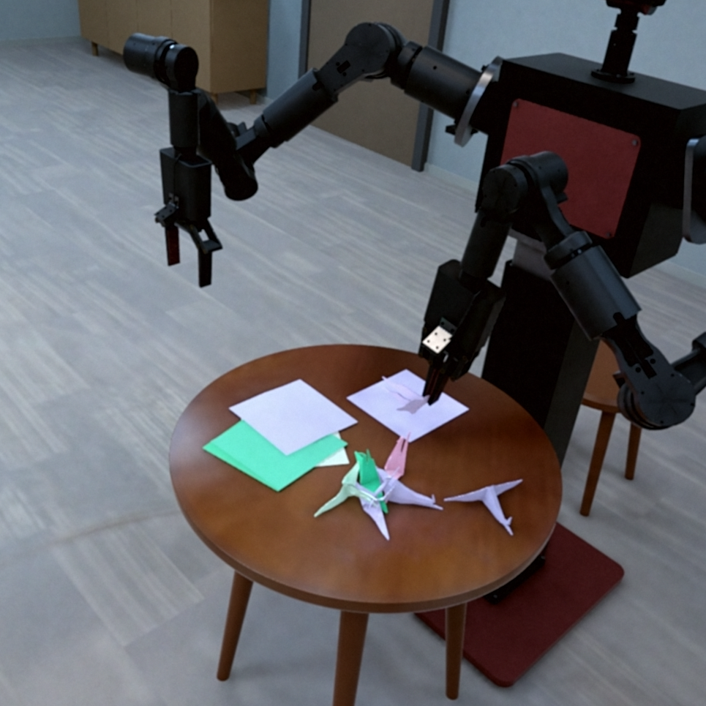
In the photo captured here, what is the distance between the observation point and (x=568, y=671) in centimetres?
157.8

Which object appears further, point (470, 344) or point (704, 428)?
point (704, 428)

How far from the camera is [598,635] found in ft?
5.448

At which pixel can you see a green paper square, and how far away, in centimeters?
(306,457), 115.2 centimeters

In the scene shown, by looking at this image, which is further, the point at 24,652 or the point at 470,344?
the point at 24,652

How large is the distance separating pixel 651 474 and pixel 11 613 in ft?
5.338

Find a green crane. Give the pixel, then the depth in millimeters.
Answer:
(368, 470), 1101 millimeters

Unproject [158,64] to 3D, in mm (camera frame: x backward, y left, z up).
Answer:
(-1164, 291, 430)

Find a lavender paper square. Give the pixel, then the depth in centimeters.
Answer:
(301, 426), 121.1 centimeters

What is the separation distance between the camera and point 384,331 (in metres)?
2.668

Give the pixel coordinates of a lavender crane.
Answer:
(415,401)

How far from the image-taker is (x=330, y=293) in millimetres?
2867

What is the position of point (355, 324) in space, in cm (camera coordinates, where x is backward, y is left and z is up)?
(-268.8, -0.8, 9.9)

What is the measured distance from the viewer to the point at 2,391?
7.202ft

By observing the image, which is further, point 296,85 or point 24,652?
point 24,652

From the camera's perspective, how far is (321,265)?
10.027ft

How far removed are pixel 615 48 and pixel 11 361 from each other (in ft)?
6.172

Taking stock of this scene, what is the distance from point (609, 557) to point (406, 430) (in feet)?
2.837

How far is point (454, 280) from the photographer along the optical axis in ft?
3.412

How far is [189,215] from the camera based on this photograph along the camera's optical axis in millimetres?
1268

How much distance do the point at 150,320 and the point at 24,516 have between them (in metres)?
0.926
